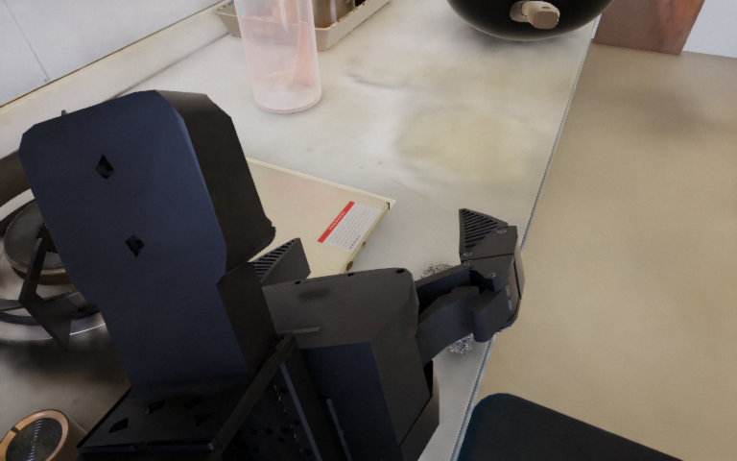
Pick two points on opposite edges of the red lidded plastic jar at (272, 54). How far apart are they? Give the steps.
Real size: about 9.5 cm
Edges: (246, 58), (316, 50)
Size in pixels = sqrt((316 - 246)^2 + (58 - 50)^2) = 70 px
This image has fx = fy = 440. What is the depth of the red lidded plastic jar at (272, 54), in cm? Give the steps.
Distance = focal length * real size / size in pixels = 440 * 9.5 / 70 = 59.7 cm
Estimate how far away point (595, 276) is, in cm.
137.7
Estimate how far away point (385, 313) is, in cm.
14.7
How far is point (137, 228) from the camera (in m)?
0.11
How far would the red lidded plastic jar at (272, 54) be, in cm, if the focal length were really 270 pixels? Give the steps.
Distance = focal length * real size / size in pixels = 270 * 9.5 / 70 = 36.6 cm
